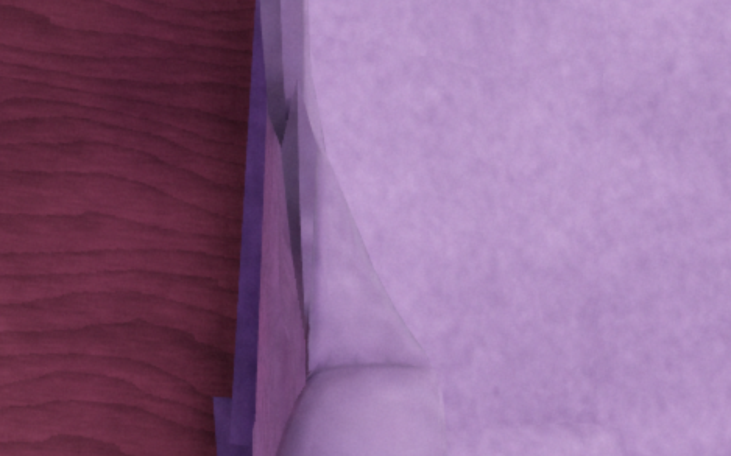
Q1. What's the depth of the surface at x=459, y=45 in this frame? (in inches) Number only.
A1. 12.9

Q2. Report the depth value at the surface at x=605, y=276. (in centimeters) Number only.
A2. 33.2

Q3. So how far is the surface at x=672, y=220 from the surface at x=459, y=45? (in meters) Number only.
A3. 0.057

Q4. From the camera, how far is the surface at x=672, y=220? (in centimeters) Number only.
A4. 34.0

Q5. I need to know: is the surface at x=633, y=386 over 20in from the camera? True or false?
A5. false

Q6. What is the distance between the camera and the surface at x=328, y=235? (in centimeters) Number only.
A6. 13.9

